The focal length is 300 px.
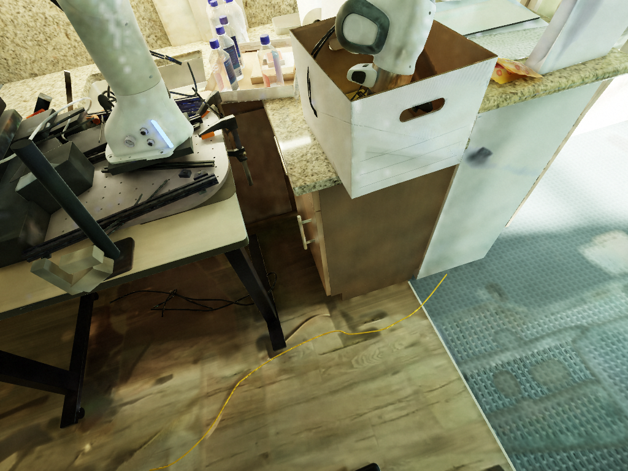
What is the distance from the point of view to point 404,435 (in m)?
1.146

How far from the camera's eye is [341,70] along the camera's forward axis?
0.896 meters

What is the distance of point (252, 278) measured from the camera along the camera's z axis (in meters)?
1.060

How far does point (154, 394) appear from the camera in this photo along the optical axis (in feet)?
4.330

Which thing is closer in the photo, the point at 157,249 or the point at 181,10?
the point at 157,249

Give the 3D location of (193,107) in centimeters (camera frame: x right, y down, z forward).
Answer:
(-37.2, -39.7, 92.7)

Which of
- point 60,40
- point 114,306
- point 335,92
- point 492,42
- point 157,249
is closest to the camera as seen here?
point 335,92

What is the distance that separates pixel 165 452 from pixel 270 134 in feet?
4.482

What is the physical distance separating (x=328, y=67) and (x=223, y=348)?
4.074ft

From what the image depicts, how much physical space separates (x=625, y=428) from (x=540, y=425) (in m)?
0.288

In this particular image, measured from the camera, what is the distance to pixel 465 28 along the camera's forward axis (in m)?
0.948

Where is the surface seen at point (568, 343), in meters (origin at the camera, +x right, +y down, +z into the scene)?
(1.086, 0.459, 1.280)

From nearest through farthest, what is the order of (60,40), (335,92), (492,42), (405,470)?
(335,92), (492,42), (405,470), (60,40)

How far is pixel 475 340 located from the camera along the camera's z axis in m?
1.322

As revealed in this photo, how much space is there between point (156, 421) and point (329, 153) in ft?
4.267

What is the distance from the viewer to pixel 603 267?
1464 millimetres

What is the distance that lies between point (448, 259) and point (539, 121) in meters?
0.727

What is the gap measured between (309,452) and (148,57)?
53.10 inches

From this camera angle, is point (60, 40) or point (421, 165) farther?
point (60, 40)

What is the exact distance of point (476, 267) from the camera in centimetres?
153.0

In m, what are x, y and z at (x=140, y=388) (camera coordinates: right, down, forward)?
(-0.774, 0.683, 1.341)

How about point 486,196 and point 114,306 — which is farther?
point 114,306

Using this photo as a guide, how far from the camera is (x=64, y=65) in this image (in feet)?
4.546
